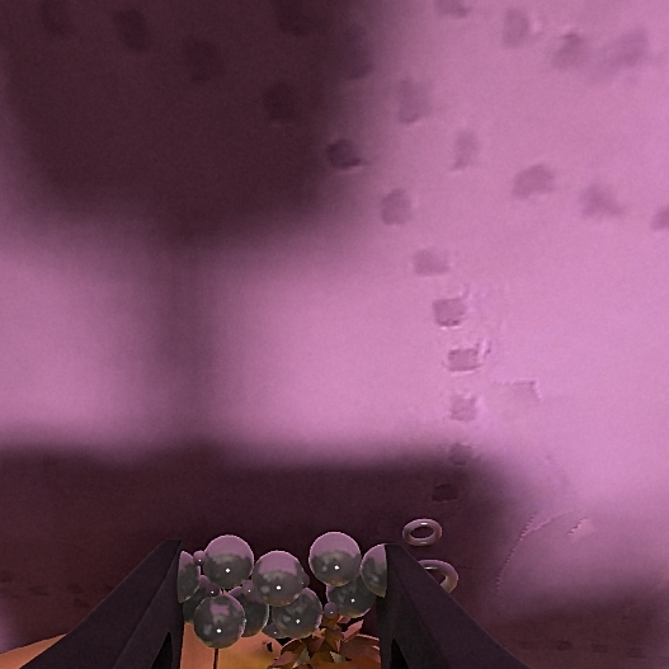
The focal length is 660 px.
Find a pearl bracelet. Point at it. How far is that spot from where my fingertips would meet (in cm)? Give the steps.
Where the fingertips would meet: at (281, 570), depth ≈ 11.1 cm
Pearl bracelet: at (227, 620), depth ≈ 10.1 cm
Ahead = object depth - fingertip depth = 10.1 - 11.1 = -1.0 cm
Right of the fingertips ≈ -0.8 cm
Down from the fingertips ≈ 0.5 cm
Distance = √(ahead² + right² + down²) = √((-1.0)² + (-0.8)² + 0.5²) = 1.4 cm
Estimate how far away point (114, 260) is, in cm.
8.1
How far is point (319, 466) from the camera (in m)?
0.10
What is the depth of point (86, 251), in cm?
8.1
